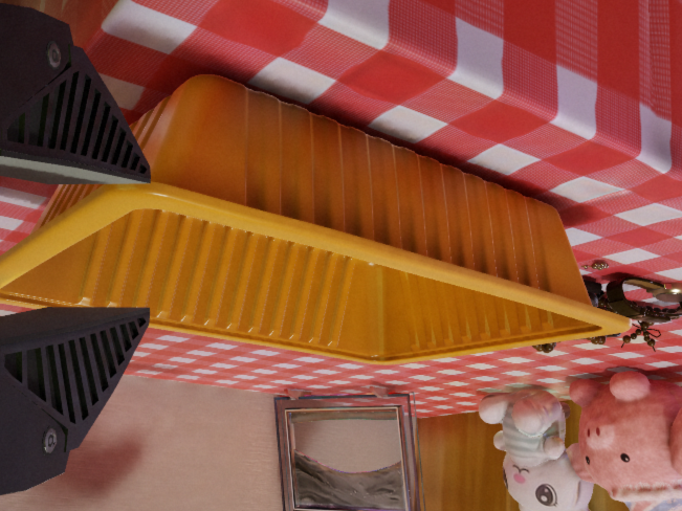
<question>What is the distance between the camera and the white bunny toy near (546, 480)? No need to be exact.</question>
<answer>roughly 94 centimeters</answer>
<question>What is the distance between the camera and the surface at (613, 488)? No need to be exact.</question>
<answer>roughly 82 centimeters</answer>
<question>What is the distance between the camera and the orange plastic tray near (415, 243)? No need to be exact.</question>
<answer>roughly 31 centimeters</answer>
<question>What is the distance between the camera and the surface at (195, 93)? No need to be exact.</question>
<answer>roughly 28 centimeters</answer>
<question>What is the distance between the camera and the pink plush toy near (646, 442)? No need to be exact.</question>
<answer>roughly 79 centimeters</answer>
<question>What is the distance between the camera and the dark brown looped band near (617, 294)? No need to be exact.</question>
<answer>roughly 50 centimeters</answer>
